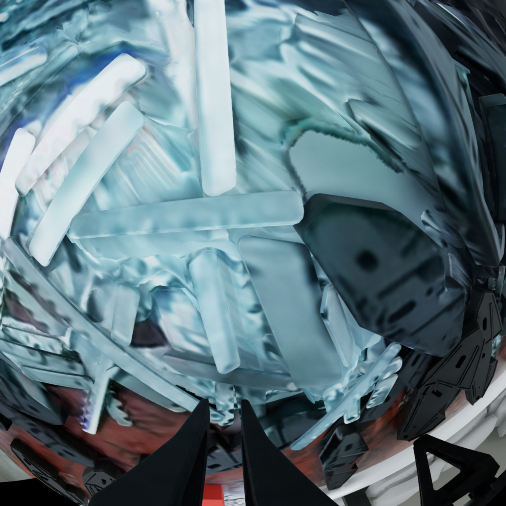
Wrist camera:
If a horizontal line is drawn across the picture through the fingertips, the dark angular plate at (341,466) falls below it.
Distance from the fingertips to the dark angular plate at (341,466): 15 cm.
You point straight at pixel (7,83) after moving 12 cm left and 16 cm up.
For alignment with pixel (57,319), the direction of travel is left.
